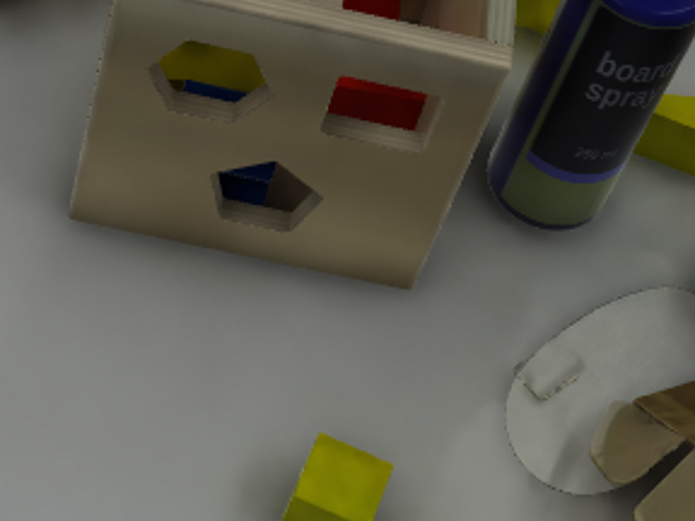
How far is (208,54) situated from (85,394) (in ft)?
0.482

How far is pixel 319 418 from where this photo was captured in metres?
0.883

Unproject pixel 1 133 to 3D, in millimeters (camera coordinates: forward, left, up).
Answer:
(926, 138, 51)

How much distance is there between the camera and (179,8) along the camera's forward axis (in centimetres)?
80.3

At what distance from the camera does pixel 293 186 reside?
92.6 centimetres

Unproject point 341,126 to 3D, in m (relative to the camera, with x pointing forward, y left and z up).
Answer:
(0.855, 0.002, 0.049)

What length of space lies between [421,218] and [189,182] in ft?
0.292

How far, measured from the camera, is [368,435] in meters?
0.884

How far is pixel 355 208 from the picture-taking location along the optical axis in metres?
0.885

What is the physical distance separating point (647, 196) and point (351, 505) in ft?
0.741

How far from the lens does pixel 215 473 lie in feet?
2.820

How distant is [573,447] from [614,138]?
120mm

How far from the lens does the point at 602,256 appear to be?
95.8 centimetres

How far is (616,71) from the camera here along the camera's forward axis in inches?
34.36
